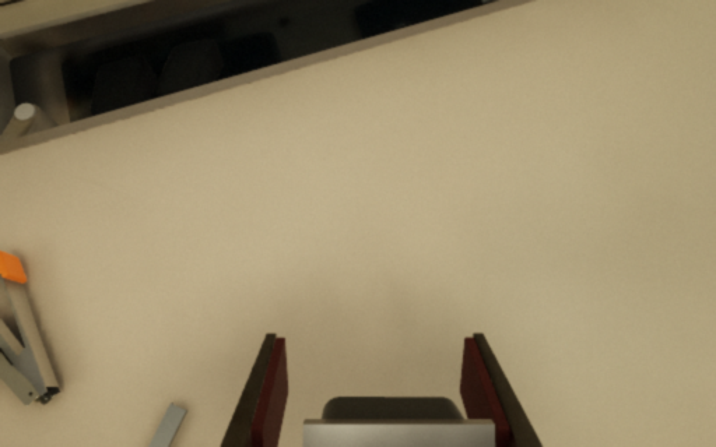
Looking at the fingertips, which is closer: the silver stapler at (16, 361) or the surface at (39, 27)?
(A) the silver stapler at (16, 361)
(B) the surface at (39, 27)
(A)
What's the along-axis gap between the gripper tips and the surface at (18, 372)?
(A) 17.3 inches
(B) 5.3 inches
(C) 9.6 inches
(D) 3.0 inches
(D)
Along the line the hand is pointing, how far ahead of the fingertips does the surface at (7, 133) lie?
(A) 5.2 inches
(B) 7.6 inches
(B)
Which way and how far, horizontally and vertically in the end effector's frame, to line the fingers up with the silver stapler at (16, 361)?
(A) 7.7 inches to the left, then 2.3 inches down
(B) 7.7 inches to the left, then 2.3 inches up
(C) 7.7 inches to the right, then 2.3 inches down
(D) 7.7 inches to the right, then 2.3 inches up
(A)
